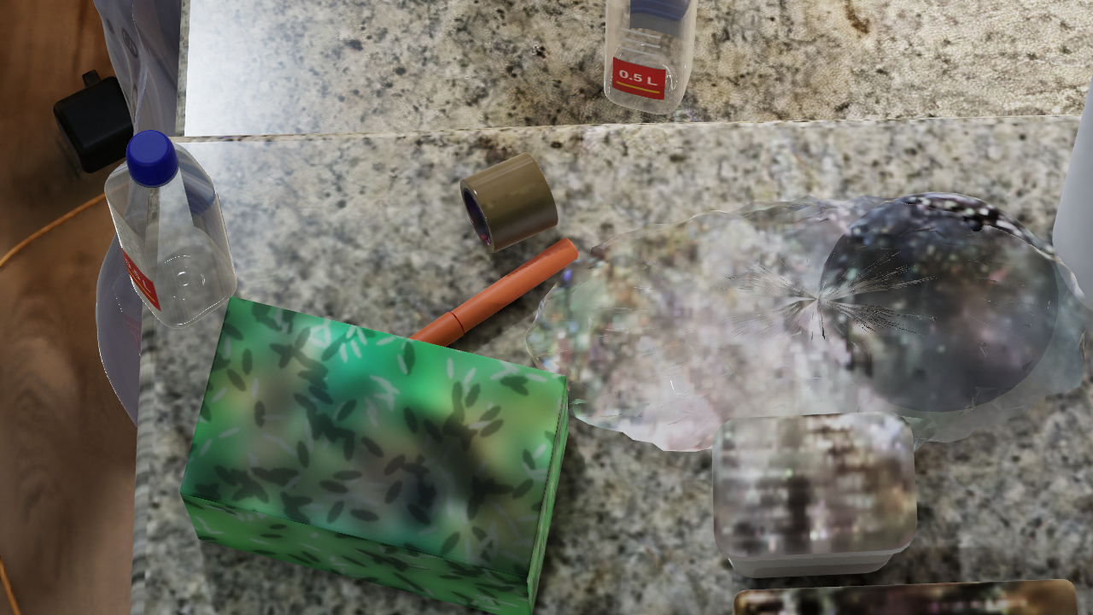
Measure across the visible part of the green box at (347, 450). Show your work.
Actual size ≈ 22.9 cm
Edge pixels: (199, 415), (554, 500)
Size in pixels = √((554 - 199)² + (500 - 415)²) = 365 px
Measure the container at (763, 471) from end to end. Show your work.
Actual size ≈ 12.8 cm
Edge pixels: (713, 499), (916, 490)
Size in pixels = √((916 - 713)² + (499 - 490)²) = 203 px
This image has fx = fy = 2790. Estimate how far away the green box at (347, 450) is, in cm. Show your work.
Distance = focal length × actual size / size in pixels = 2790 × 22.9 / 365 = 175.0 cm
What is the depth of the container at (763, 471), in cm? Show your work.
Distance = focal length × actual size / size in pixels = 2790 × 12.8 / 203 = 175.9 cm
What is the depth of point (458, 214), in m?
1.916
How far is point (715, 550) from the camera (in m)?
1.799
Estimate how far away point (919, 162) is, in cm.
193.2
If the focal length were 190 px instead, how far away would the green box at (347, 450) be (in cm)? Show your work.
Distance = focal length × actual size / size in pixels = 190 × 22.9 / 365 = 11.9 cm
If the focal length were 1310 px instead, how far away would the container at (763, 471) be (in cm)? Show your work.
Distance = focal length × actual size / size in pixels = 1310 × 12.8 / 203 = 82.6 cm
